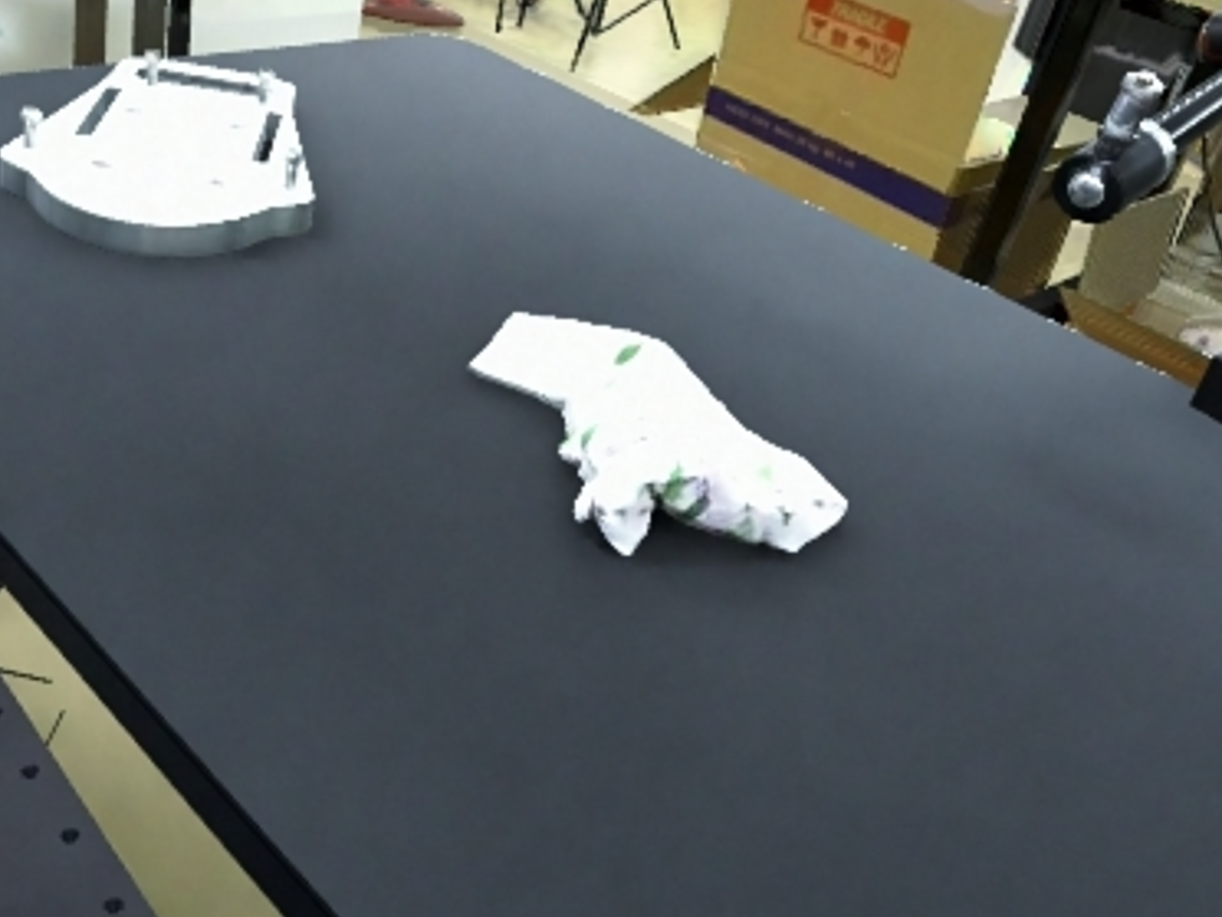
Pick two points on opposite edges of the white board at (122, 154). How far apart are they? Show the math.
Physical size ≈ 18.1 cm
Edges: (0, 154), (302, 154)
Size in the image = 302 - 0 = 302 px
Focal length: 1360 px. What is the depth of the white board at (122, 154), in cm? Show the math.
Depth = focal length × physical size / size in the image = 1360 × 18.1 / 302 = 81.5 cm
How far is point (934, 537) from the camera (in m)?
0.661
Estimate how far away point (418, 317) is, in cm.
76.9
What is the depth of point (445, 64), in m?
1.181
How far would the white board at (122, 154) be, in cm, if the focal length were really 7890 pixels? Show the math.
Depth = focal length × physical size / size in the image = 7890 × 18.1 / 302 = 472.9 cm
